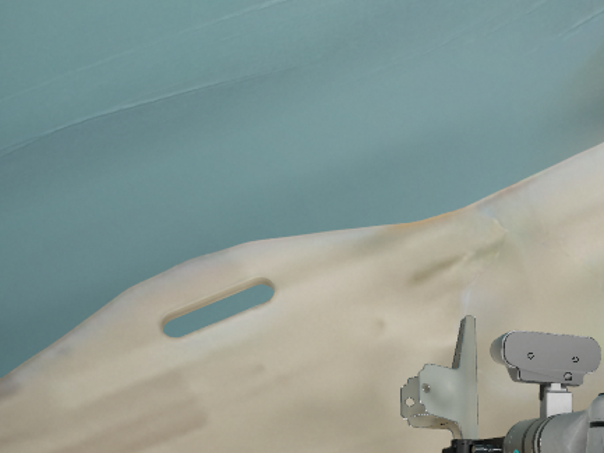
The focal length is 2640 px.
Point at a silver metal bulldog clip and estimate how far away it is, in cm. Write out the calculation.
Position in the image: (445, 392)
Endpoints: (412, 377), (476, 377)
Size in the image = 476 − 412 = 64 px
Real size ≈ 6.3 cm
Depth = focal length × real size ÷ size in the image = 2640 × 6.3 ÷ 64 = 259.9 cm
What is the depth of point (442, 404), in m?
2.563
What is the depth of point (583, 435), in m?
2.310
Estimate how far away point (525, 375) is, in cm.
237.6
